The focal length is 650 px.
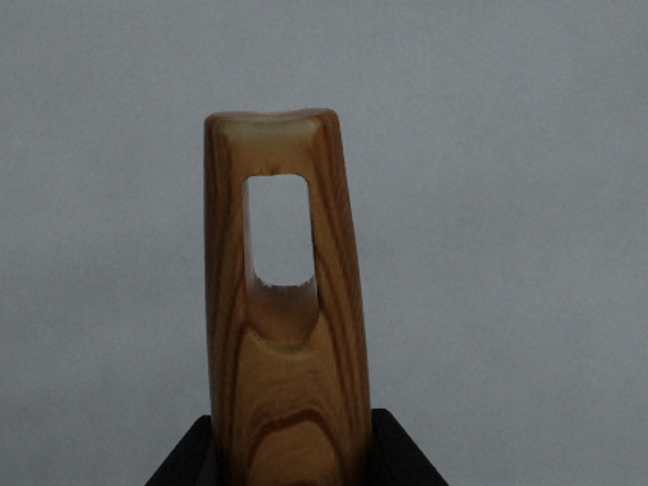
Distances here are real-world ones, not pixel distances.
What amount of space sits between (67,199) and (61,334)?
4.3 cm

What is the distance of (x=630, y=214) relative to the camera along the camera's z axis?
0.23m

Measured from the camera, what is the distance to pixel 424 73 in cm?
21.3

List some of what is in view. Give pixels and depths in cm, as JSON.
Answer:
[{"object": "kitchen utensil", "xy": [319, 404], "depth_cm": 8.6}]

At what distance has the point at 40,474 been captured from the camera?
0.707 feet

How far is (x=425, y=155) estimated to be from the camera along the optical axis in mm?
218

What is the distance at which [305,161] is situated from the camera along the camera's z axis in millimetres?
75

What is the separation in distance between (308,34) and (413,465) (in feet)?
0.51

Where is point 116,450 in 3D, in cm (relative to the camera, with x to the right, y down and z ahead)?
(-6.9, 6.9, 21.8)

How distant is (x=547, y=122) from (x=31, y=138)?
0.17m

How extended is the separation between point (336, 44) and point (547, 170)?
0.279 feet

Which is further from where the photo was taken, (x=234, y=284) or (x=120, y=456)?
(x=120, y=456)

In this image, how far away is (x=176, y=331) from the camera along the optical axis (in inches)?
8.44

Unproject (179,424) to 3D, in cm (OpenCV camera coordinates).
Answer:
(-4.9, 6.1, 22.0)

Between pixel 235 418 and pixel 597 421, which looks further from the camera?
pixel 597 421

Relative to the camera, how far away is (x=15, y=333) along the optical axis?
206 mm

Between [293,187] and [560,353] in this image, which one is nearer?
[293,187]

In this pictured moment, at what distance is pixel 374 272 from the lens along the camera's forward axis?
0.22 m
